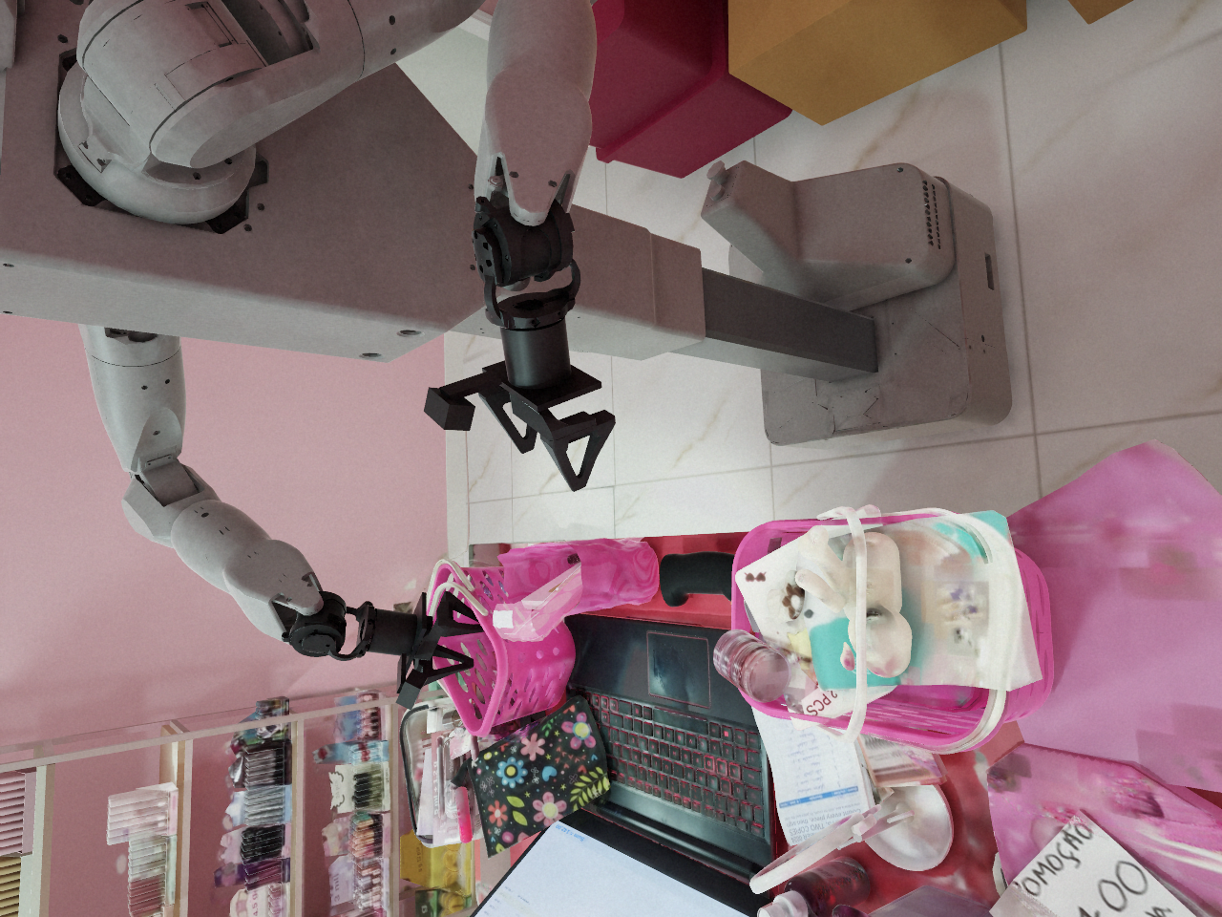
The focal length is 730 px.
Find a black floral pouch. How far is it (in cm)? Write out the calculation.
Location: (510, 786)
Opposite edges: (478, 809), (601, 738)
Span in pixels = sqrt((601 - 478)^2 + (809 - 738)^2) = 142 px
Actual span: about 19.8 cm
Distance from the camera = focal length * actual span / span in pixels = 730 * 19.8 / 142 = 101.8 cm
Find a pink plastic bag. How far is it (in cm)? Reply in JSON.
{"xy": [620, 582], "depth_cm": 86.7}
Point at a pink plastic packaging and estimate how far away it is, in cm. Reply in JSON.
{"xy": [537, 625], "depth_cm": 81.6}
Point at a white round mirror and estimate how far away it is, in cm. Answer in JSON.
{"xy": [916, 821], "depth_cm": 64.7}
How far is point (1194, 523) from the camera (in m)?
0.493
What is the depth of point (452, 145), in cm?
89.6
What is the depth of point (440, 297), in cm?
86.2
